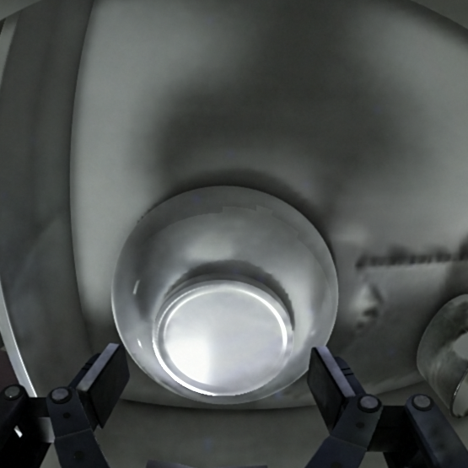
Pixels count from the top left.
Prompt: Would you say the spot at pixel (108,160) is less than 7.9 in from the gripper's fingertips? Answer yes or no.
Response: yes

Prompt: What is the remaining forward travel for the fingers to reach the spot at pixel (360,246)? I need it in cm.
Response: 5.1 cm more.

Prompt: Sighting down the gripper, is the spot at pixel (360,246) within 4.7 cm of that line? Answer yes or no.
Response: no

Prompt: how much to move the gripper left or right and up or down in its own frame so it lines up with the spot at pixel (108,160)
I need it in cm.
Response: It's 7.5 cm to the left and 10.1 cm up.

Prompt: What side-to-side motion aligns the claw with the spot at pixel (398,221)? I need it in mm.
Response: Probably 129 mm to the right.

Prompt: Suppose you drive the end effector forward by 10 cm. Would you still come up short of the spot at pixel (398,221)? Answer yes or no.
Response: no

